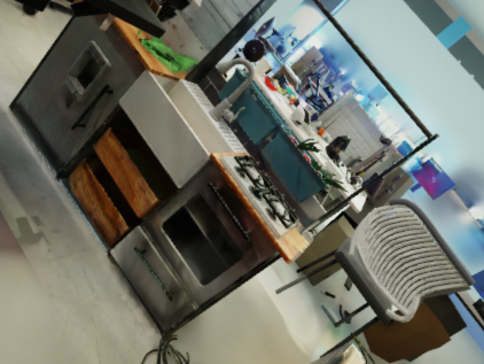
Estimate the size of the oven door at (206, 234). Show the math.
Actual span ≈ 32.4 cm
Opposite edges: (177, 195), (237, 277)
Apparent span = √((237 - 177)² + (277 - 195)²) = 102 px
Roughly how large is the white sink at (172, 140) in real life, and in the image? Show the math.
Actual span ≈ 35.3 cm
Opposite edges: (132, 84), (196, 174)
Apparent span = √((196 - 132)² + (174 - 84)²) = 110 px
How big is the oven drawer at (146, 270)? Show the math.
Actual span ≈ 33.2 cm
Opposite edges: (124, 237), (179, 319)
Apparent span = √((179 - 124)² + (319 - 237)²) = 99 px
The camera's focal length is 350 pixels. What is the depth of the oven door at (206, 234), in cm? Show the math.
Depth = focal length · actual span / apparent span = 350 · 32.4 / 102 = 111.2 cm
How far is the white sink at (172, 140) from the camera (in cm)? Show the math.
Depth = focal length · actual span / apparent span = 350 · 35.3 / 110 = 112.3 cm
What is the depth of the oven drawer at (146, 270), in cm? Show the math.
Depth = focal length · actual span / apparent span = 350 · 33.2 / 99 = 117.4 cm
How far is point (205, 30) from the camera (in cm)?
126.1
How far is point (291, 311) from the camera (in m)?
2.038
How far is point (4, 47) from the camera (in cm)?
152.4
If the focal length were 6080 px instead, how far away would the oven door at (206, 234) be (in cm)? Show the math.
Depth = focal length · actual span / apparent span = 6080 · 32.4 / 102 = 1931.3 cm
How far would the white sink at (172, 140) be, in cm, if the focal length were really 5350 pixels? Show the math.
Depth = focal length · actual span / apparent span = 5350 · 35.3 / 110 = 1716.9 cm
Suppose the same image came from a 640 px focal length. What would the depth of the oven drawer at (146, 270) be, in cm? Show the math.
Depth = focal length · actual span / apparent span = 640 · 33.2 / 99 = 214.6 cm
